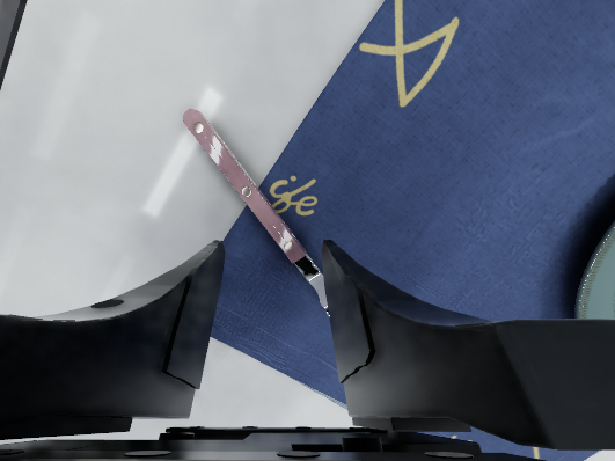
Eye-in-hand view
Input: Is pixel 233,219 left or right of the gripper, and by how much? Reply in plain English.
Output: For pixel 233,219: 2.9 centimeters to the left.
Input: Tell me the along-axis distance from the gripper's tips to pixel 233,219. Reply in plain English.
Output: 3.4 centimeters.
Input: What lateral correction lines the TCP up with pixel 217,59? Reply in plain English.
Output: Should be 3.3 centimeters to the left.
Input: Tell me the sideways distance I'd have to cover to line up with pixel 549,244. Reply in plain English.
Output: 19.6 centimeters to the right, more or less.
